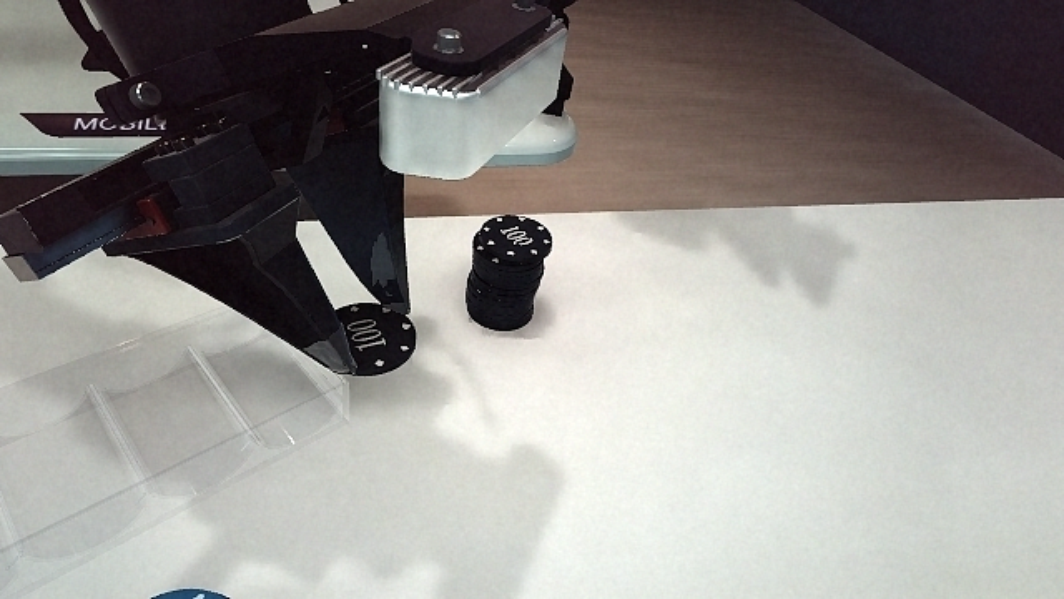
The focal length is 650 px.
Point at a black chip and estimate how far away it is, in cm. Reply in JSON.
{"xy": [507, 233], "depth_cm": 34.3}
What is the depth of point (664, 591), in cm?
25.9
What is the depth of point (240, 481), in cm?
26.9
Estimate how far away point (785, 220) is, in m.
0.50
